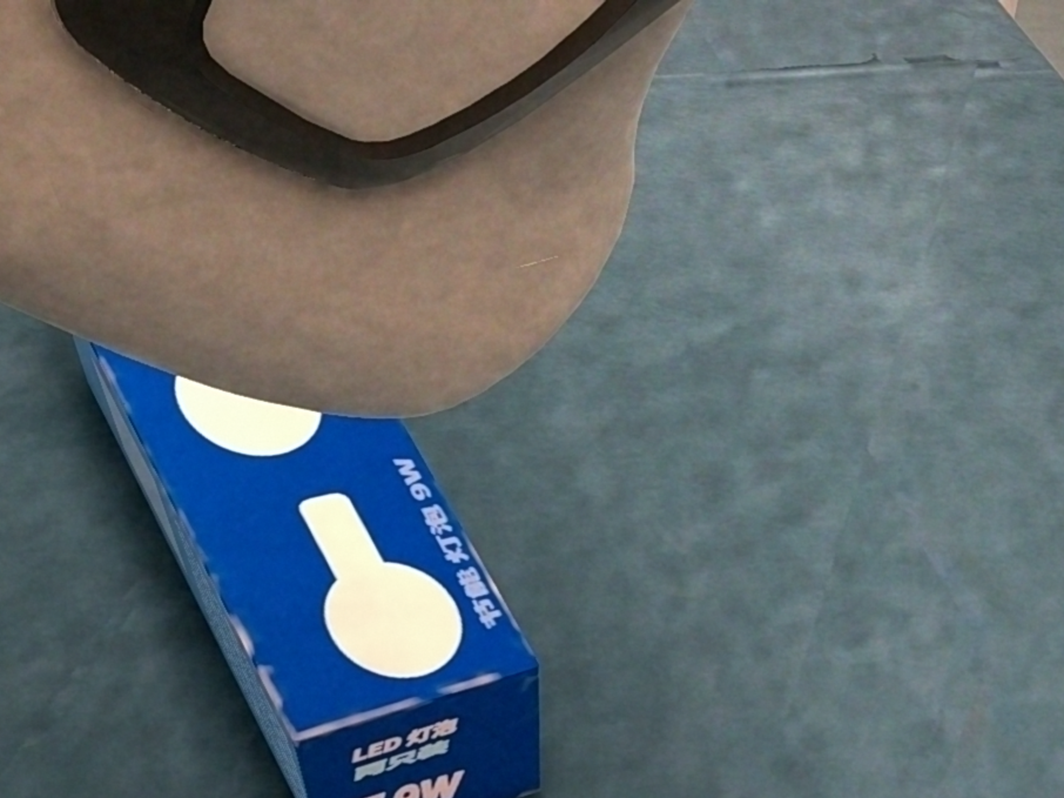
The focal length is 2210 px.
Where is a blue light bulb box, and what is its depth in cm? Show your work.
Pixel: (342, 515)
Edge pixels: (203, 613), (442, 494)
Size in pixels = √((442 - 203)² + (613 - 494)²) = 267 px
Real size ≈ 6.1 cm
Distance = focal length × real size / size in pixels = 2210 × 6.1 / 267 = 50.5 cm
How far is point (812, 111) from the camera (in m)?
0.742
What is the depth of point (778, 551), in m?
0.558
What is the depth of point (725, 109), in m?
0.737
